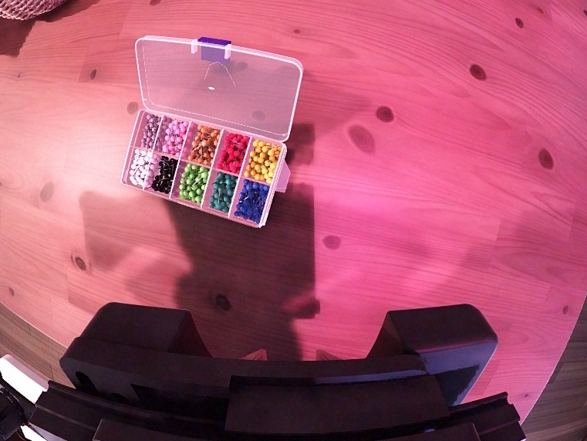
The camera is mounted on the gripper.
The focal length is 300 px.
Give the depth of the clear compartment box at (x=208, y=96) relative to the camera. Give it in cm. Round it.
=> 19 centimetres
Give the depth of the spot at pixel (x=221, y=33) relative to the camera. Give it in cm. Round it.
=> 21 centimetres
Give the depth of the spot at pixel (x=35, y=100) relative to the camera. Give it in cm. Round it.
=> 23 centimetres
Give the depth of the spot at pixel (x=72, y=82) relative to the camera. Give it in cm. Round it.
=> 22 centimetres
